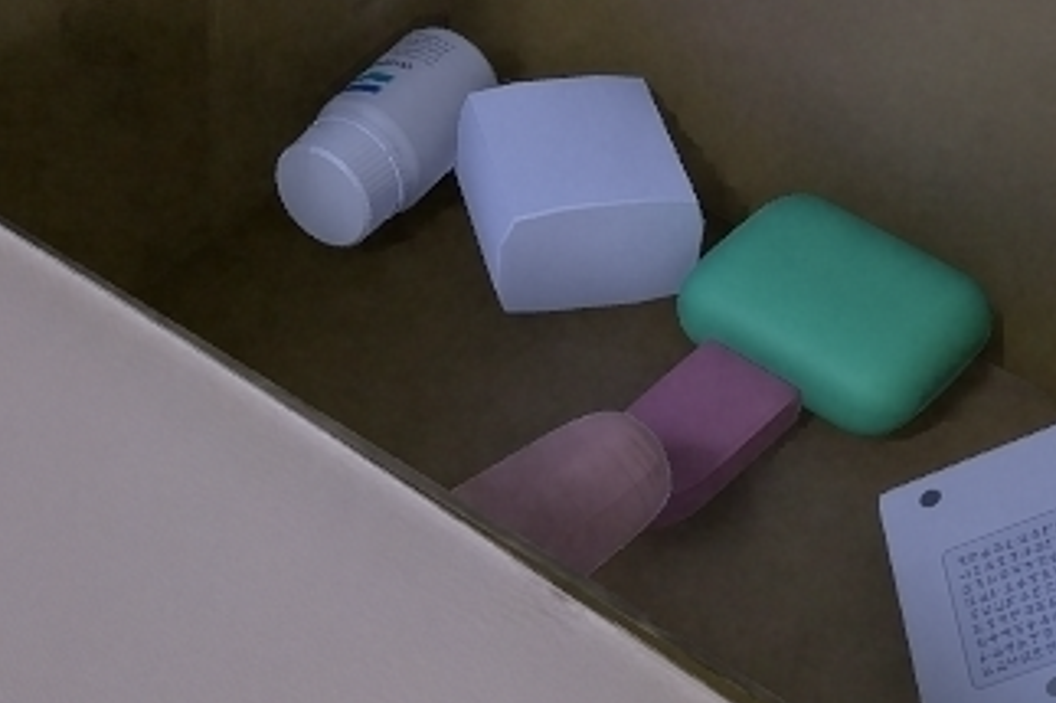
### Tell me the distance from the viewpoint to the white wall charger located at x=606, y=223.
17 in

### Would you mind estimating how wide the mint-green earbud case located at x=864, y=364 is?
2 in

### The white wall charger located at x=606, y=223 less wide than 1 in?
nope

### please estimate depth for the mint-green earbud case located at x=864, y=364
17 in

